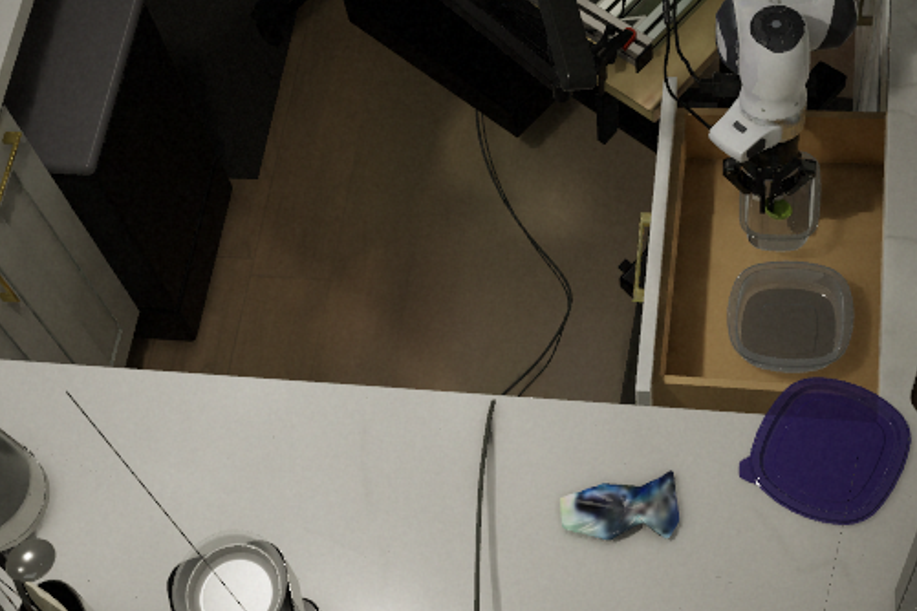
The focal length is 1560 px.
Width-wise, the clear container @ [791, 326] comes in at 0.17 m.
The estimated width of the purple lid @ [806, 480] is 0.18 m.
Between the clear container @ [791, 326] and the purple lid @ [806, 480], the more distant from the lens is the clear container.
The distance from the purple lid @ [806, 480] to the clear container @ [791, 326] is 0.39 m.
